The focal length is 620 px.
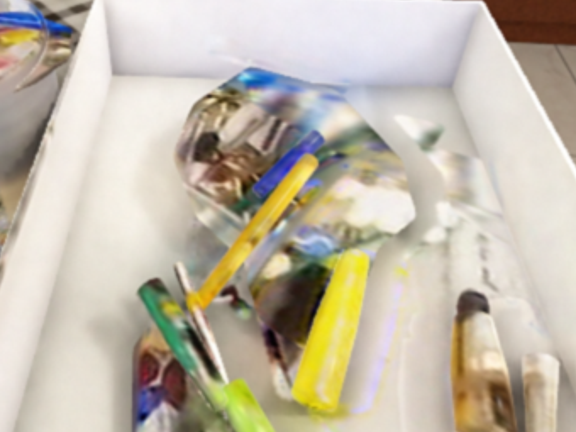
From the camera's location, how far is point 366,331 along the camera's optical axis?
24.7 centimetres

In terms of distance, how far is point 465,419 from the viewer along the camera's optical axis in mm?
209

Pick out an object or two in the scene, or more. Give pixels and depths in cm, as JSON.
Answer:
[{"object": "small yellow cylinder", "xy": [331, 361], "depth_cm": 22.0}, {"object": "thin rod", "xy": [190, 302], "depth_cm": 22.1}, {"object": "small tapered cylinder", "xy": [492, 419], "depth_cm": 20.5}]

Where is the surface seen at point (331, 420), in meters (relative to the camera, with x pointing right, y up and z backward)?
(0.014, -0.070, -0.221)

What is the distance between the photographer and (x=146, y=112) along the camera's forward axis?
0.33 metres

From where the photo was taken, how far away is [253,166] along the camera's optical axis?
0.28 meters

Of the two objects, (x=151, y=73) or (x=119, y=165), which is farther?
(x=151, y=73)

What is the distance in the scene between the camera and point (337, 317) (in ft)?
0.76

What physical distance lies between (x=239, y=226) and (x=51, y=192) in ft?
0.25

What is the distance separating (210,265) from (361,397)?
3.14 inches

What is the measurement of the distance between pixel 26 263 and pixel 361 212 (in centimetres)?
13.6

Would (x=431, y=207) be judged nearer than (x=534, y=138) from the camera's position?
No

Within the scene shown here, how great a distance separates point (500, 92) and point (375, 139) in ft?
0.21

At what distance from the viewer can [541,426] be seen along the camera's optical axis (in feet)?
0.69

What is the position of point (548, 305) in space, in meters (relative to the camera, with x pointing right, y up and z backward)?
(0.100, -0.035, -0.258)

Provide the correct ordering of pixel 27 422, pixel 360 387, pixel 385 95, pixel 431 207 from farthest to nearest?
pixel 385 95 → pixel 431 207 → pixel 360 387 → pixel 27 422

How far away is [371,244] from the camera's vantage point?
0.26 meters

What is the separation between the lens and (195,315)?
21.8 cm
